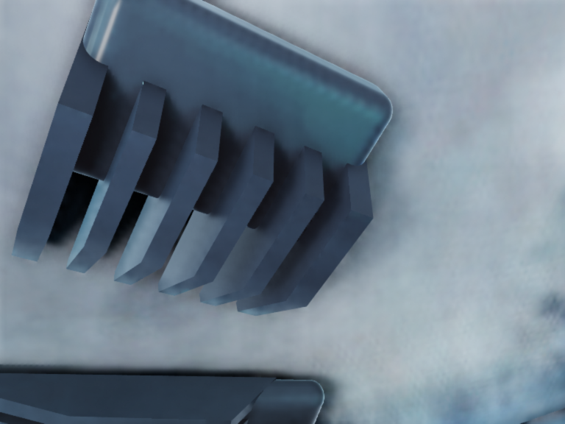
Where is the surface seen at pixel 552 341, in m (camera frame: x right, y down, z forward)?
(0.056, 0.027, 0.111)

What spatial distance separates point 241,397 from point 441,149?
5.2cm

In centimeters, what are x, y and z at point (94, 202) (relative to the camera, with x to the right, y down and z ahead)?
(-2.3, -0.1, 6.5)

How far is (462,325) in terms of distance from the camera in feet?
0.336

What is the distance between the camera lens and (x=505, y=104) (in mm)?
78

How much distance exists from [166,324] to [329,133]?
4.4 cm

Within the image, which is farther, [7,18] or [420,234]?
[420,234]

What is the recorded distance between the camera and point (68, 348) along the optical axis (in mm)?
87

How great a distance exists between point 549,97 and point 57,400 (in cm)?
8.7

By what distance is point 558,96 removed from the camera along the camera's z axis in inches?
3.12

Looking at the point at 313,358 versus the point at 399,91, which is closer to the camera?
the point at 399,91

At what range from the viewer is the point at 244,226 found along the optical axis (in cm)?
6.1

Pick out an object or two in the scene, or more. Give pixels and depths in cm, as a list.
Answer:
- black clipper guard (132, 90): 5.7 cm

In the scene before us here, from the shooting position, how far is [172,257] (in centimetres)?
7.7

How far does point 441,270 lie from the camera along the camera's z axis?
0.094 m

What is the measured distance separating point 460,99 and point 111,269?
0.186ft

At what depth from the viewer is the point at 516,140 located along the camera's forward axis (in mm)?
82
